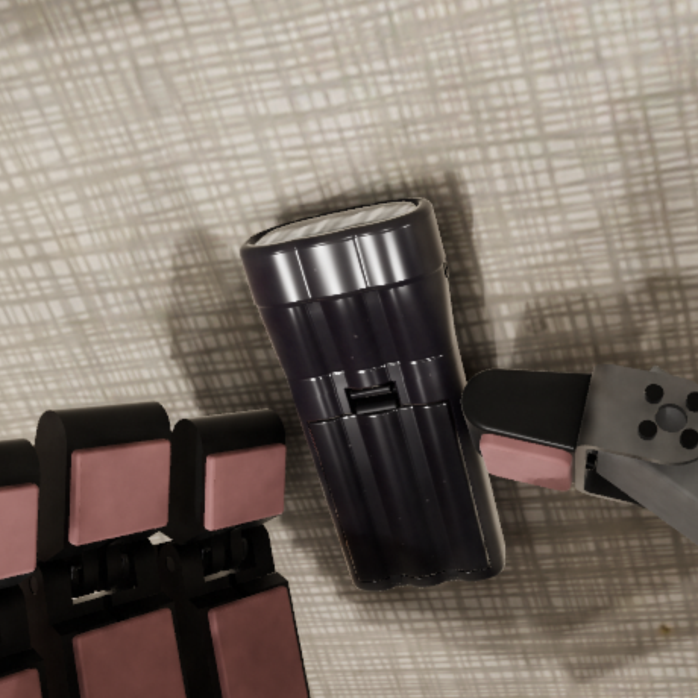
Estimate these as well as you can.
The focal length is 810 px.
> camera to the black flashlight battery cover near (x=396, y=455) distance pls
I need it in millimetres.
207
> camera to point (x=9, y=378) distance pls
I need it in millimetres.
251
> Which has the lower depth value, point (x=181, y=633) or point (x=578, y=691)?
point (x=181, y=633)
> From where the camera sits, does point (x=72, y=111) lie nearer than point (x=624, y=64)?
no
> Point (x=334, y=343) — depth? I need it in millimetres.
198
